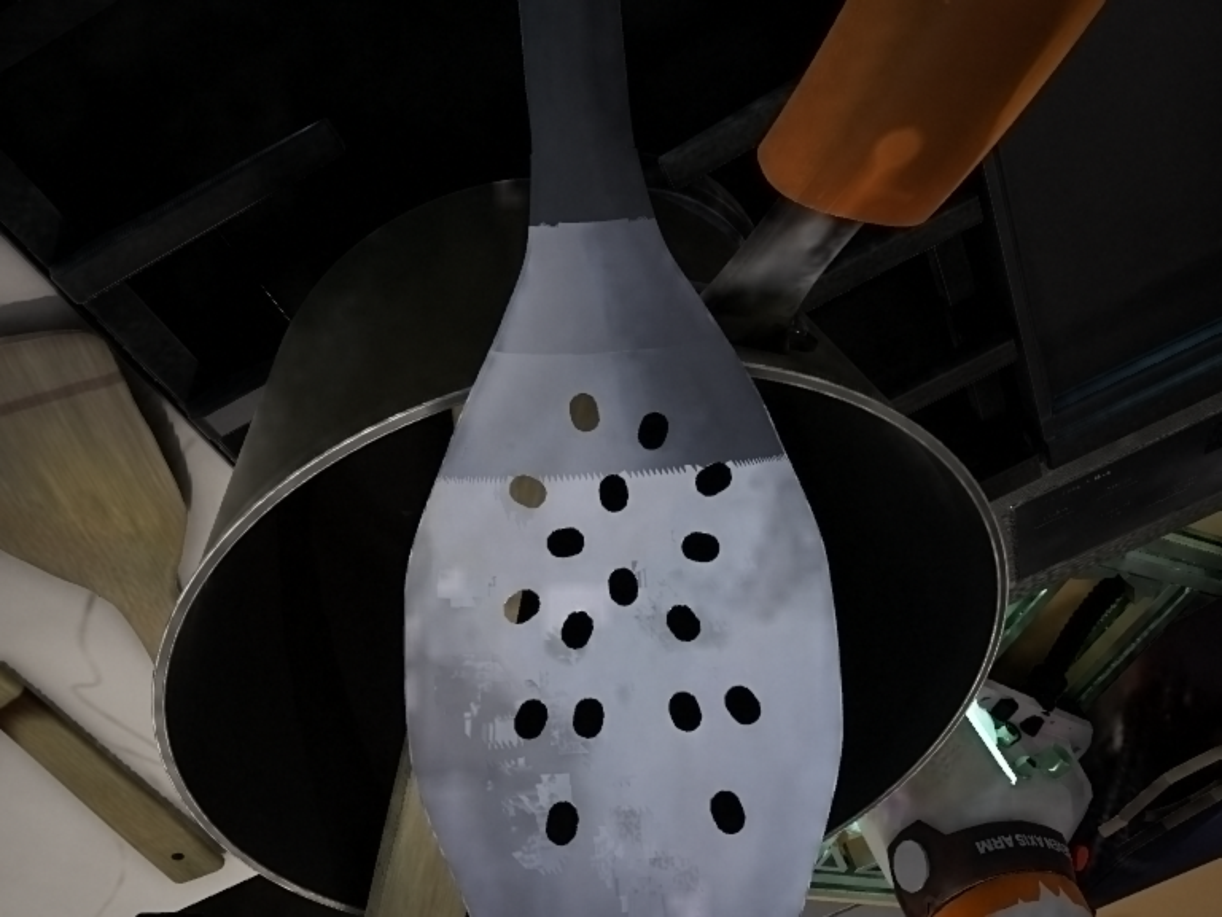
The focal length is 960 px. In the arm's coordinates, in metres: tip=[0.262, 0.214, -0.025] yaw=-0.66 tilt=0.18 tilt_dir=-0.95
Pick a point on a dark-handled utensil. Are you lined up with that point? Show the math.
Dark-handled utensil: at (624, 293)
Going straight down, the gripper lands at: (557, 567)
Gap right in the picture ~ 0.015 m
Gap up in the picture ~ 0.037 m
Picture right, in the arm's axes = (cos(yaw), sin(yaw)) = (cos(-0.66), sin(-0.66)) = (0.790, -0.613)
Picture up, in the arm's axes = (-sin(yaw), cos(yaw)) = (0.613, 0.790)
Move = gap right * picture right + gap up * picture up = 0.015 * (0.790, -0.613) + 0.037 * (0.613, 0.790) = (0.035, 0.020) m
Goal = tip + move = (0.262, 0.214) + (0.035, 0.020) = (0.297, 0.234) m
Distance to move = sqrt(0.035**2 + 0.020**2) = 0.040 m
Lined up (within 0.02 m)? 0.040 >= 0.02, so no
